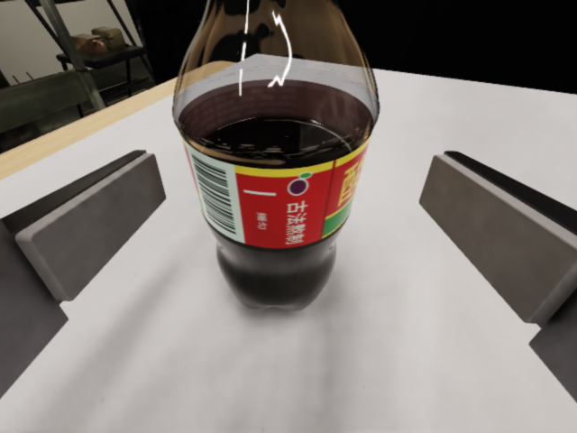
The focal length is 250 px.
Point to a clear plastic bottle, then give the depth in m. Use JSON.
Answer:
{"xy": [312, 113], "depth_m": 0.055}

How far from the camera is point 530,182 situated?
8.71 inches

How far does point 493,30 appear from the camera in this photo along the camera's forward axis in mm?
1019

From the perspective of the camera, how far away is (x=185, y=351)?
0.119 m

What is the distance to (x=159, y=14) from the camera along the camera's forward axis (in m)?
1.040

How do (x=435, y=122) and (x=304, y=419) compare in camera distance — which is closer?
(x=304, y=419)

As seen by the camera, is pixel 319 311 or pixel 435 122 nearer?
pixel 319 311

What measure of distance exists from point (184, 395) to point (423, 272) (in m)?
0.142

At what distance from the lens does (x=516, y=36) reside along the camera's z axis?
39.14 inches

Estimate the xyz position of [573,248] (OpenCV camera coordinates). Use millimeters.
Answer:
(44, 5, 43)

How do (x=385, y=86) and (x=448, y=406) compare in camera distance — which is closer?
(x=448, y=406)

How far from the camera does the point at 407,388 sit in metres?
0.115

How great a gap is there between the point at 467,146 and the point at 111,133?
367 millimetres

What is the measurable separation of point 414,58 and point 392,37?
163 mm

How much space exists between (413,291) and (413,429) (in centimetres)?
6.4

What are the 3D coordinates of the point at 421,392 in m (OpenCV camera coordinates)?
(0.057, 0.077, 0.114)

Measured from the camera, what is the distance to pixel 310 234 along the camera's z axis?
82mm

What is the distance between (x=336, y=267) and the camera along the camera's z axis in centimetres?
15.6
